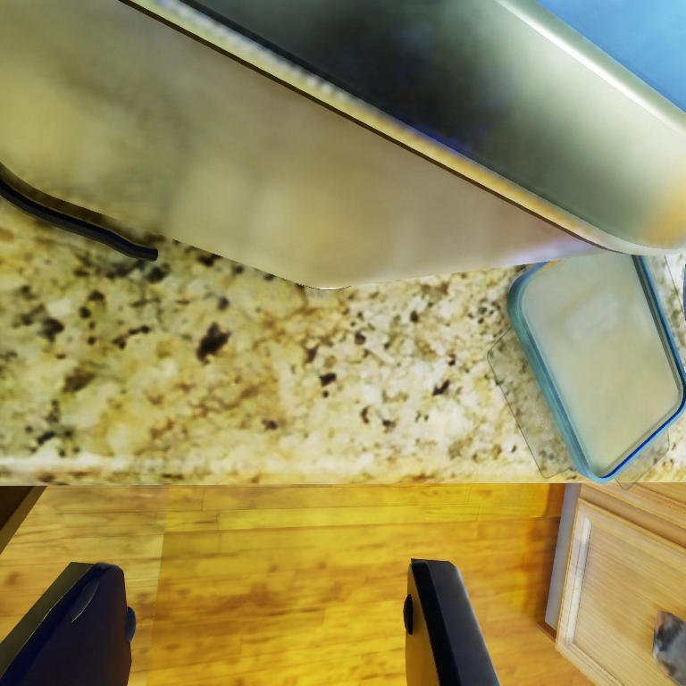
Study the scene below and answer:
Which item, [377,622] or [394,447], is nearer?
[394,447]

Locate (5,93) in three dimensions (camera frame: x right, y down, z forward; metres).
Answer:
(-0.065, -0.048, 0.086)

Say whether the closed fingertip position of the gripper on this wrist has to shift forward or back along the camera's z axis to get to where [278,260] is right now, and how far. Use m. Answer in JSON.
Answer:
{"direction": "forward", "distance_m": 0.103}

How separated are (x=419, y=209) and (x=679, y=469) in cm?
40.8

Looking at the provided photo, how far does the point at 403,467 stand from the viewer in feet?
0.907

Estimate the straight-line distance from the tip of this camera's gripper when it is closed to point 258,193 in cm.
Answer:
8.1

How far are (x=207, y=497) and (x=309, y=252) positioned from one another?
3.651 ft

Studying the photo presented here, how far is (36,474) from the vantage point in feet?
0.683

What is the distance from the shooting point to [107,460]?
21.8 centimetres

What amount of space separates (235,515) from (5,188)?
1.102m

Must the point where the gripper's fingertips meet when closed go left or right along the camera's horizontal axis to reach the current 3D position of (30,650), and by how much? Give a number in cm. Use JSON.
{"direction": "left", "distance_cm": 2.4}

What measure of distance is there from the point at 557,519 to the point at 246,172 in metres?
1.764

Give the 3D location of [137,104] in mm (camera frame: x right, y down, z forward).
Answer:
(-34, -39, 74)

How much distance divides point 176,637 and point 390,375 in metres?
1.203

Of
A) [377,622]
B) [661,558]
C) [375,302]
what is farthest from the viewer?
[377,622]

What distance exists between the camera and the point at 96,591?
0.206ft

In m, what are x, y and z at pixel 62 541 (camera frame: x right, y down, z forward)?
(-0.633, 0.449, 1.019)

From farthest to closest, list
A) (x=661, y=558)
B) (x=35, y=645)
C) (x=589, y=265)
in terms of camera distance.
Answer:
1. (x=661, y=558)
2. (x=589, y=265)
3. (x=35, y=645)

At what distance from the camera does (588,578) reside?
4.465ft

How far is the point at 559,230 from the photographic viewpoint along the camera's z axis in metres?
0.073

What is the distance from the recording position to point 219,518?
113.9 centimetres

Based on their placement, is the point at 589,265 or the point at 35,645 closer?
the point at 35,645

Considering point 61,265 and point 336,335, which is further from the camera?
point 336,335

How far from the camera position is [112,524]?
105.3 cm

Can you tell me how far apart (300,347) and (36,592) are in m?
1.153

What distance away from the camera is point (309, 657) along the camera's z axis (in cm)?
126.2

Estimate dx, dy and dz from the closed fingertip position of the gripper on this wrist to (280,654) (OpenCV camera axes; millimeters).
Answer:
(-157, 807, 1157)
